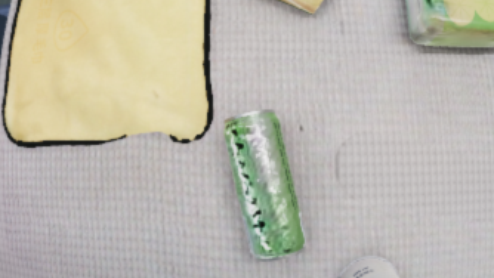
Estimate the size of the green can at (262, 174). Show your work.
Real size: about 13.9 cm
Edges: (248, 112), (281, 258)
Apparent size = sqrt((281 - 248)^2 + (258 - 112)^2) = 150 px
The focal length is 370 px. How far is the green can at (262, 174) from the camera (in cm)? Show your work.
Distance from the camera = focal length * real size / apparent size = 370 * 13.9 / 150 = 34.3 cm
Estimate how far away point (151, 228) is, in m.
0.39
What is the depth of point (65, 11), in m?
0.41
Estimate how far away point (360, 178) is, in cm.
39.2
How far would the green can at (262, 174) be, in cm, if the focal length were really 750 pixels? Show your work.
Distance from the camera = focal length * real size / apparent size = 750 * 13.9 / 150 = 69.5 cm
